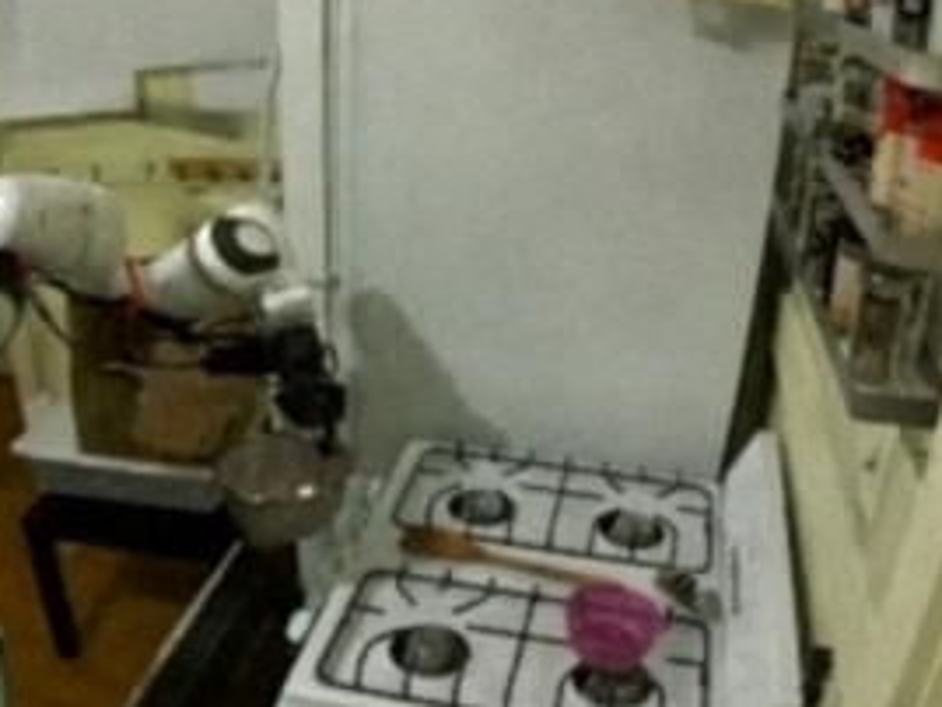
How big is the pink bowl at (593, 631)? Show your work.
Actual span ~ 11.2 cm
Edge pixels: (568, 628), (660, 628)
Span in the image = 660 - 568 = 92 px
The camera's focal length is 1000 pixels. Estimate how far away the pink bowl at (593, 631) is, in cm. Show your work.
Distance = focal length * actual span / span in the image = 1000 * 11.2 / 92 = 121.7 cm
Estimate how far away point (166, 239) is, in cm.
244.8
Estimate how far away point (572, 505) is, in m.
1.517
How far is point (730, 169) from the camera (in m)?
1.332
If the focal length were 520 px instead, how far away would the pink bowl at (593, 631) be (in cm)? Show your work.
Distance = focal length * actual span / span in the image = 520 * 11.2 / 92 = 63.3 cm
